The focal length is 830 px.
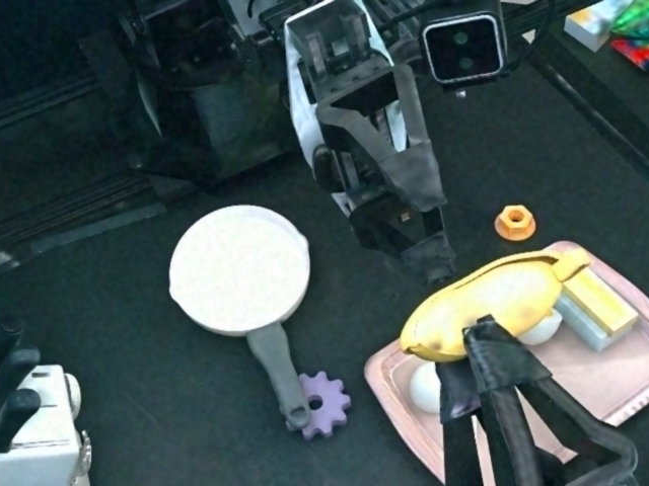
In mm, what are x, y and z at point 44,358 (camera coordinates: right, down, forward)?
(-235, 97, 693)

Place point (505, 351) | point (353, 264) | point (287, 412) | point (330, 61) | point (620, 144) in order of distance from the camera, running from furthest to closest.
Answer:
point (620, 144), point (353, 264), point (287, 412), point (330, 61), point (505, 351)

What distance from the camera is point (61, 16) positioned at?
2.993 feet

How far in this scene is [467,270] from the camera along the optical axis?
2.318ft

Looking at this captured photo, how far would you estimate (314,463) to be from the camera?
2.016 ft

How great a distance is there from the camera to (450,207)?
2.463 feet

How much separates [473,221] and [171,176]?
277 mm

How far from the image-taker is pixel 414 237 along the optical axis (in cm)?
73.4

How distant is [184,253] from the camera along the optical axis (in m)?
0.709

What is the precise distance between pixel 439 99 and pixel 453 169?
0.314 ft

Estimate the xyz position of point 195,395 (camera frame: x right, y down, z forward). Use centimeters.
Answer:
(-10.3, 12.1, 65.9)

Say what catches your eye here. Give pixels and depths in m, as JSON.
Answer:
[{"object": "white pan", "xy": [232, 269], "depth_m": 0.718}, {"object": "purple toy gear", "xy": [338, 417], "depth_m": 0.624}, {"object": "banana", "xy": [444, 320], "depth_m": 0.346}, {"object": "orange toy nut", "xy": [501, 226], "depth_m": 0.725}, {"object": "toy knife", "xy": [11, 424], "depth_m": 0.479}]

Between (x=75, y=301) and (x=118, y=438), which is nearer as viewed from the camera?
(x=118, y=438)

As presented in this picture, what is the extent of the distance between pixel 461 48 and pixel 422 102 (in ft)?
1.156

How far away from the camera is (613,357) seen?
641mm

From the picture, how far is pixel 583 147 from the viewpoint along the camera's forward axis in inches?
30.67

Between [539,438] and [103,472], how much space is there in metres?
0.325

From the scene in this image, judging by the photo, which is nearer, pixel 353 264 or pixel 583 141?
pixel 353 264
